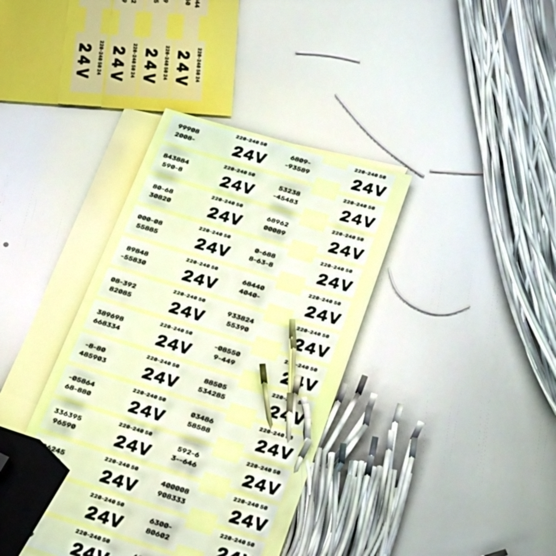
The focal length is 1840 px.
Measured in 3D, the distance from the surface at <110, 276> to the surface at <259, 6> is 16.2 cm.
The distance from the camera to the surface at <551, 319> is 81.0 cm.
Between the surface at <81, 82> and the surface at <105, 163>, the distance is 4.4 cm.
